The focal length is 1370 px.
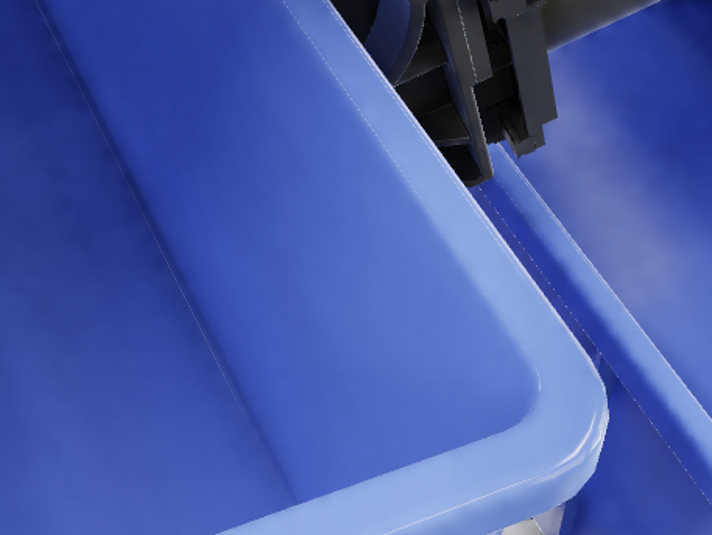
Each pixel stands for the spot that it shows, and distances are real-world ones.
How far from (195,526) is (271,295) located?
83mm

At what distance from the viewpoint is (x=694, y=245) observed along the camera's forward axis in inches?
30.43

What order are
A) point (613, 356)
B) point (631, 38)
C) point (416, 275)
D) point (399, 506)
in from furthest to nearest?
point (631, 38) > point (613, 356) > point (416, 275) > point (399, 506)

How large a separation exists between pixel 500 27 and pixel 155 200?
0.172 meters

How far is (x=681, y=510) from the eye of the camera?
1.683ft

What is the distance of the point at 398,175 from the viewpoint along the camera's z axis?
318 millimetres

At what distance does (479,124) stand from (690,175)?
424mm

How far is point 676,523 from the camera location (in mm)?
519

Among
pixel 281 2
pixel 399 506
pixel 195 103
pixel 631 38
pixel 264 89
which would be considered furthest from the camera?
pixel 631 38

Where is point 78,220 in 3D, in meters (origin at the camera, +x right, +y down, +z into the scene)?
(-0.108, -0.018, 0.533)

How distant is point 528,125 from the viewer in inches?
16.87

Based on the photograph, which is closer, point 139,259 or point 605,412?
point 605,412

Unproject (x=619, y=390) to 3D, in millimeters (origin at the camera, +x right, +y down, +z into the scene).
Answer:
(101, 47, 530)

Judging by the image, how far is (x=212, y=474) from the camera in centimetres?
45.9

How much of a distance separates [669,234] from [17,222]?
39.4 centimetres

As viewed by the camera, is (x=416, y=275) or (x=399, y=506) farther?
(x=416, y=275)

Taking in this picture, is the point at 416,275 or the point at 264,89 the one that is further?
the point at 264,89

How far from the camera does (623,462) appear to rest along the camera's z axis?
545 millimetres

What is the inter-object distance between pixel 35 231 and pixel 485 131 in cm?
18.8

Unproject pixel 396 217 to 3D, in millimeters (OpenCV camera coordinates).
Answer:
(10, -12, 324)

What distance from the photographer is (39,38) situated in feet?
1.992

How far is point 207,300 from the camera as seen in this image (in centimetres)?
49.0

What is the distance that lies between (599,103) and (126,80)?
0.409 metres
